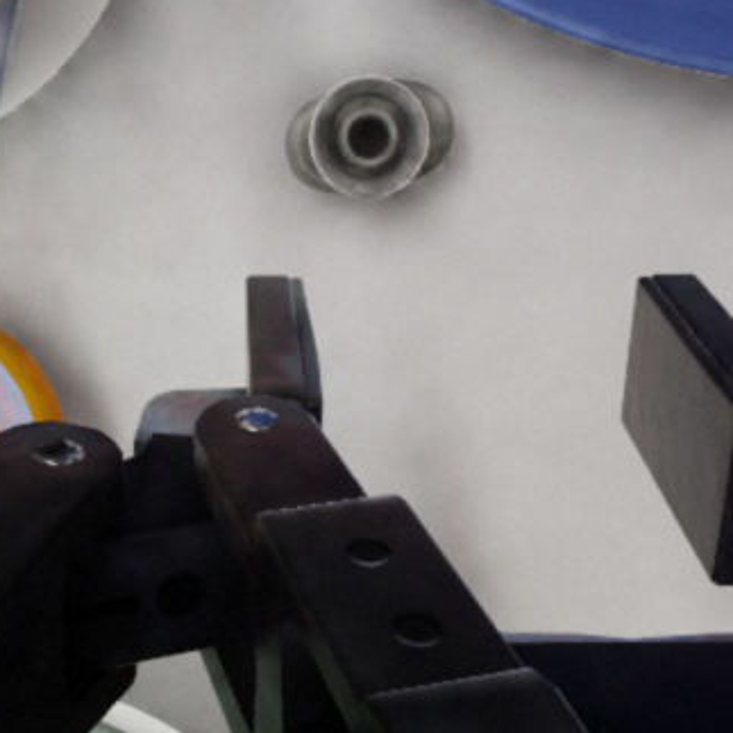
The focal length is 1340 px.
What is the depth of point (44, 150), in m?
0.254
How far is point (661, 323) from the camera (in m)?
0.157
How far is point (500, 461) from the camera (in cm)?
24.7
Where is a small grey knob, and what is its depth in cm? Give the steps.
Pixel: (355, 128)
Endpoints: (286, 136), (453, 136)
Apparent size = 453 - 286 = 167 px
True size ~ 2.9 cm
Distance from the camera = focal length * true size / apparent size = 1340 * 2.9 / 167 = 23.3 cm
